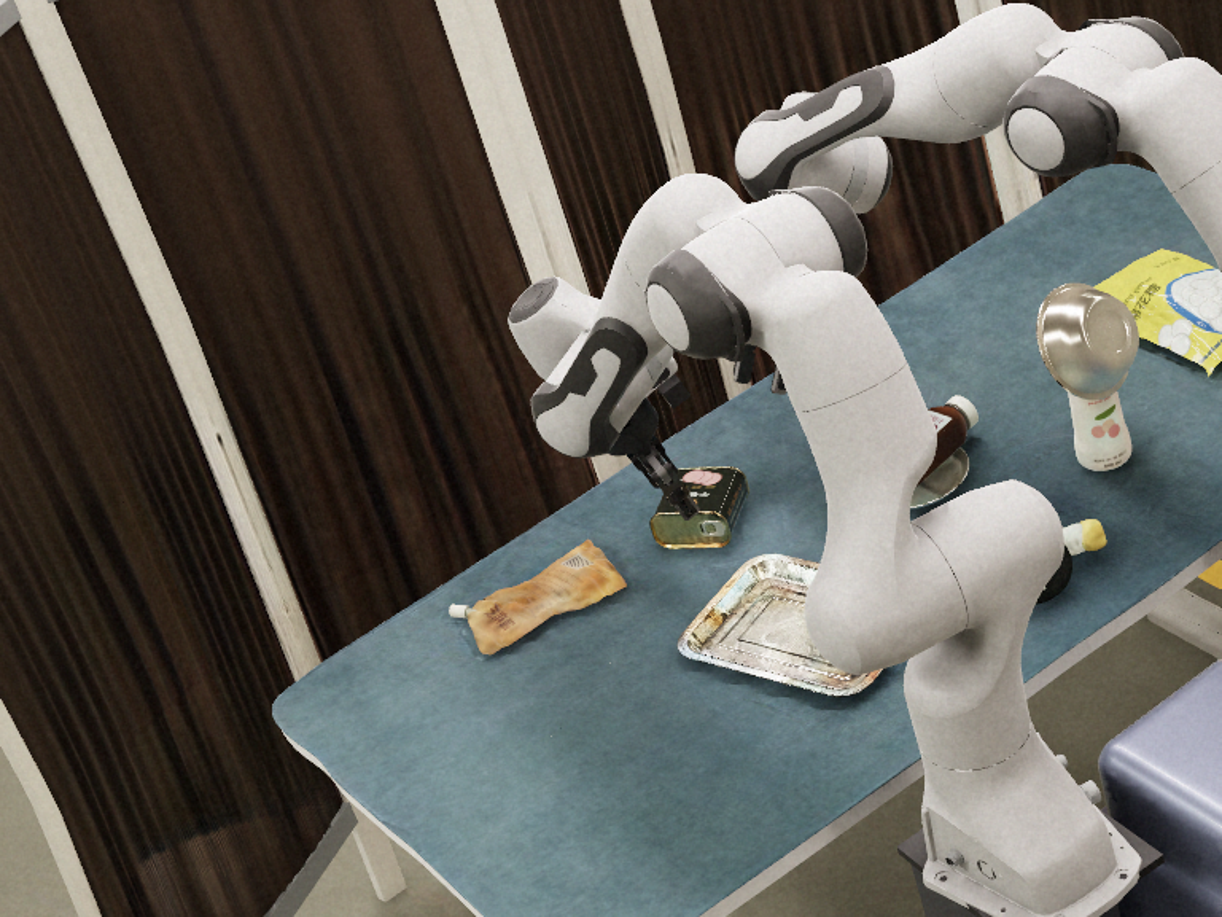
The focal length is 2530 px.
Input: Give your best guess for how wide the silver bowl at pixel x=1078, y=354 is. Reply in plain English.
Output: Approximately 0.12 meters.
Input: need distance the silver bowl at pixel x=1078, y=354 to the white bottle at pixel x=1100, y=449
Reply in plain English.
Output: roughly 0.15 meters
